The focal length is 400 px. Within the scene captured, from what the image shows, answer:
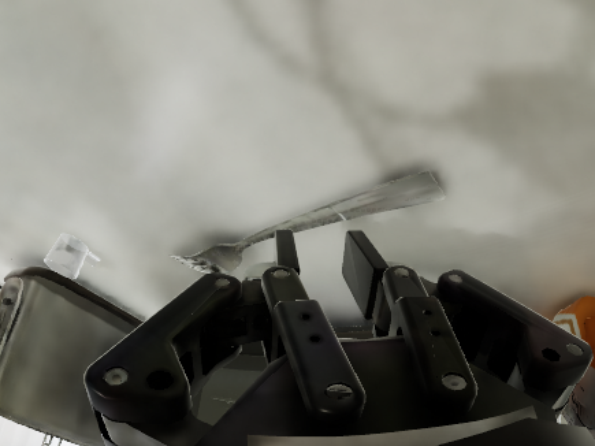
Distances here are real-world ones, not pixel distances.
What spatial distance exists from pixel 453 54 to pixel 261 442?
0.413 feet

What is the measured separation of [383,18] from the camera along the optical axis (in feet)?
0.38

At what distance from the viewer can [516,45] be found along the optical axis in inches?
4.34

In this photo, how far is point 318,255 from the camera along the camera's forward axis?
247mm

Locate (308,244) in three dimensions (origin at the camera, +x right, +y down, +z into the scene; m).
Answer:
(0.007, 0.013, 0.238)

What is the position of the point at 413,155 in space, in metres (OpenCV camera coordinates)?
(0.049, -0.028, 0.163)

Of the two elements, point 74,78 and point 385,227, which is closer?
point 74,78

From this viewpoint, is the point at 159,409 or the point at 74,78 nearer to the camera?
the point at 159,409

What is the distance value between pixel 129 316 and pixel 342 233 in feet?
1.13

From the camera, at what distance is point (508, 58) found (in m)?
0.12

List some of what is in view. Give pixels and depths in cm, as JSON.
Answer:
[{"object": "small scoop", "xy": [62, 261], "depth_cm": 29.0}]

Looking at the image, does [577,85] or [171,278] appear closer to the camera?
[577,85]

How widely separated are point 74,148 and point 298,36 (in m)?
0.15

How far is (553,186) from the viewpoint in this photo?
156 mm

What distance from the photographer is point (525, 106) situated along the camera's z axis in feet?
0.42

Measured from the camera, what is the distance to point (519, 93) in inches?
4.91

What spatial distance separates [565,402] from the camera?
94mm

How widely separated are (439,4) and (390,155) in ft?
0.23
